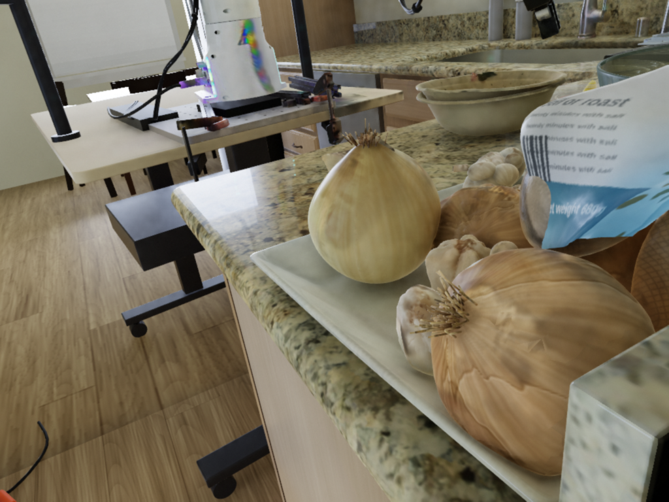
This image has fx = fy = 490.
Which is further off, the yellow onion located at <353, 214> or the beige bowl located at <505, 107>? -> The beige bowl
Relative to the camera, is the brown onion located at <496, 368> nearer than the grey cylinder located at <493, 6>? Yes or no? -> Yes
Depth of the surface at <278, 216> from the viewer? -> 52.3cm
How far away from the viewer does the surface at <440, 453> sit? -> 22.4cm
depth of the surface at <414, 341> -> 24.3cm
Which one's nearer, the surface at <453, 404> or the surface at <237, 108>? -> The surface at <453, 404>
